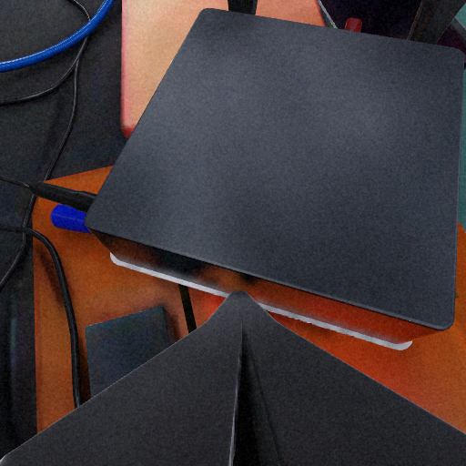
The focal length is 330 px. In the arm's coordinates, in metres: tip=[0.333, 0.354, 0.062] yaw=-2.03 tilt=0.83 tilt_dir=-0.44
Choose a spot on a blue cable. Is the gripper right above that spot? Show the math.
Blue cable: pixel (6, 65)
Where the gripper would land: (238, 331)
Gap right in the picture ≈ -0.139 m
Gap up in the picture ≈ 0.155 m
Picture right, in the arm's axes = (cos(yaw), sin(yaw)) = (cos(-2.03), sin(-2.03)) = (-0.443, -0.896)
Picture up, in the arm's axes = (-sin(yaw), cos(yaw)) = (0.896, -0.443)
Move = gap right × picture right + gap up × picture up = -0.139 × (-0.443, -0.896) + 0.155 × (0.896, -0.443) = (0.200, 0.056) m
Target = tip + move = (0.333, 0.354) + (0.200, 0.056) = (0.533, 0.410) m
Distance to move = √(0.200² + 0.056²) = 0.208 m
Lined up (within 0.02 m)? 0.208 ≥ 0.02, so no
